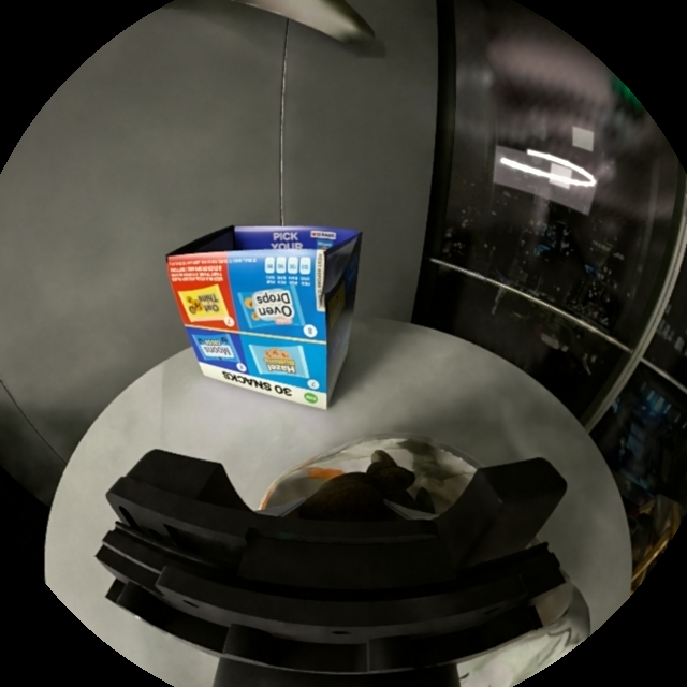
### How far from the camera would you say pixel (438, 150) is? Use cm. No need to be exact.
134 cm

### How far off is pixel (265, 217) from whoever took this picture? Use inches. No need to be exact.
28 in

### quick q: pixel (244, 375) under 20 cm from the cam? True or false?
false

